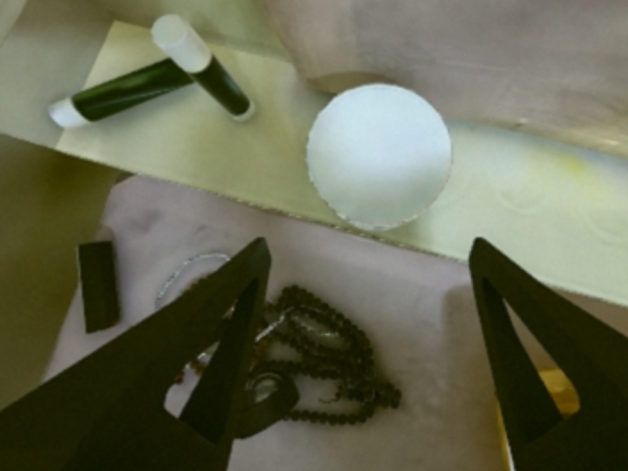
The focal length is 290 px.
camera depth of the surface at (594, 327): 5.7 centimetres
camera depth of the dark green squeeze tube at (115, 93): 19.0 centimetres
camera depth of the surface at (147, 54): 20.5 centimetres
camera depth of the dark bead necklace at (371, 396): 24.8 centimetres
